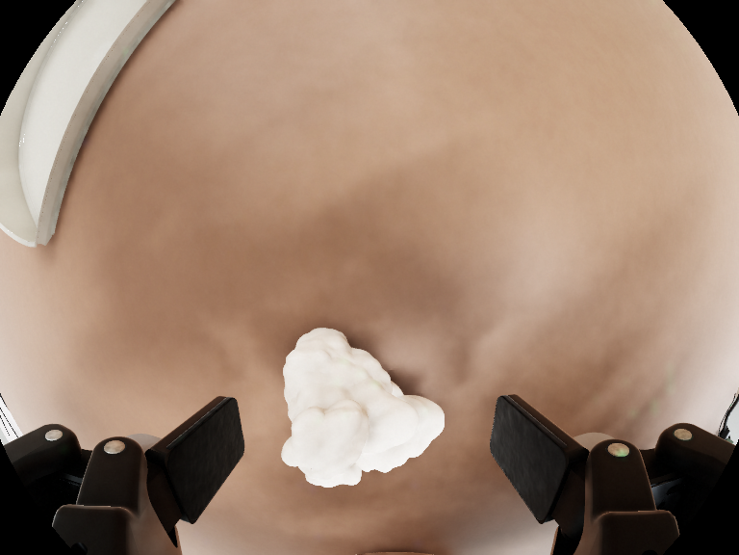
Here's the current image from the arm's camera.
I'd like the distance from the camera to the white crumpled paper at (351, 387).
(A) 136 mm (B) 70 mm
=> B
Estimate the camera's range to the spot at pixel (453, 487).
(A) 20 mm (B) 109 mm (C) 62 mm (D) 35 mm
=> B
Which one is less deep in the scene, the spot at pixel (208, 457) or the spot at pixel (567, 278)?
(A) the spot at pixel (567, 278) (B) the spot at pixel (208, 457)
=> B
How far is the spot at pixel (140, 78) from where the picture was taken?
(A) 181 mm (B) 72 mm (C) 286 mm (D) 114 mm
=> B
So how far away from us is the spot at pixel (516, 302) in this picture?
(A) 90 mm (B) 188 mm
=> A
